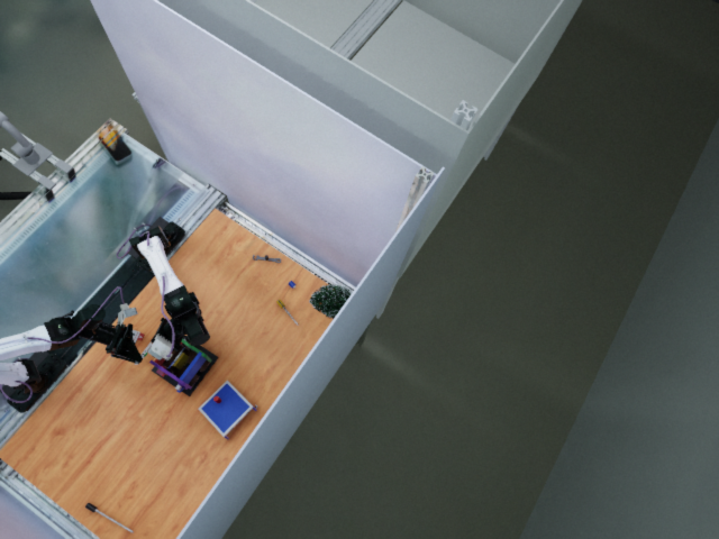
Query: Quick one: depth of the lid at [218, 410]?
Result: 177 centimetres.
Query: Give the depth of the spot at [291, 129] relative to the camera.
Result: It's roughly 133 centimetres from the lens.
Query: please estimate depth for the spot at [181, 503]
Result: Close to 169 centimetres.
Query: Give me the range from the camera to the spot at [100, 225].
Result: It's 199 centimetres away.
